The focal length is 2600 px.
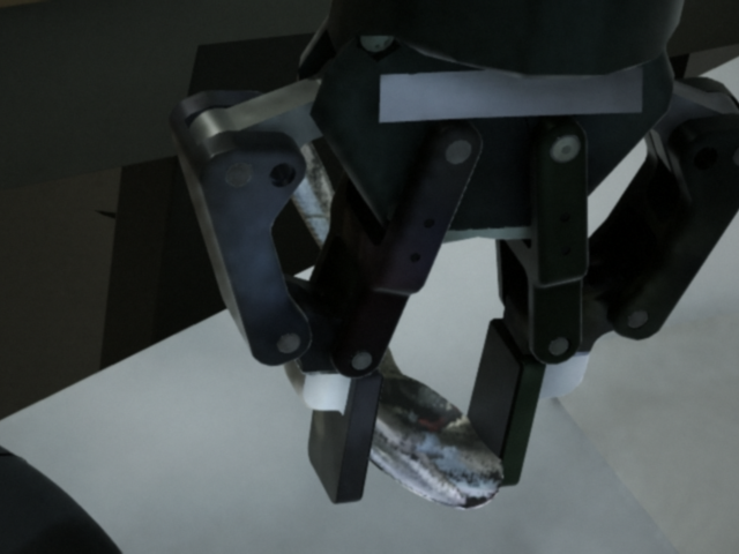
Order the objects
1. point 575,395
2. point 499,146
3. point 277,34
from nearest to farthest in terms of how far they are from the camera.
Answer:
1. point 499,146
2. point 575,395
3. point 277,34

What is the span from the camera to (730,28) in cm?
124.5

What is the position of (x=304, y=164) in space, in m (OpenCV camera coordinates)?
(-0.014, -0.024, 0.547)

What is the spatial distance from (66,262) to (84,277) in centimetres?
2.4

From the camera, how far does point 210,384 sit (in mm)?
772

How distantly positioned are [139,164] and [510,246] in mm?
578

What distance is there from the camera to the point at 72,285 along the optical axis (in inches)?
81.22

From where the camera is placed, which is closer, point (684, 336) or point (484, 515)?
point (484, 515)

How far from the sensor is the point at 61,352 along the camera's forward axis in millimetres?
1991

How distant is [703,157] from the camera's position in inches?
23.04

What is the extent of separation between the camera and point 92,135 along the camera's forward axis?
1091mm

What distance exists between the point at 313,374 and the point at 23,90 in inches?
19.06

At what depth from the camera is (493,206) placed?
22.54 inches

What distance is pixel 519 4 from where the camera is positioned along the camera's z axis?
1.699 ft

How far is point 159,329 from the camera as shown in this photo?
1177mm

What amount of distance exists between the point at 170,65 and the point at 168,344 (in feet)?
1.057

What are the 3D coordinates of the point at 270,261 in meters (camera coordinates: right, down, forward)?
(-0.021, -0.003, 0.558)

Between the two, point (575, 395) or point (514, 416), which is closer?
point (514, 416)

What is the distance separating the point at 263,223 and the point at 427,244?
37 millimetres

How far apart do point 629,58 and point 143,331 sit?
0.676 meters

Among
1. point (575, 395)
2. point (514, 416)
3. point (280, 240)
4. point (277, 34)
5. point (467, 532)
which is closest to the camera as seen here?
point (514, 416)

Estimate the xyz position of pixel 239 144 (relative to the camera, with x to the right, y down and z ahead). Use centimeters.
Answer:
(-2.7, -2.8, 54.2)

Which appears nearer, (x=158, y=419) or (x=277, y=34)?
(x=158, y=419)
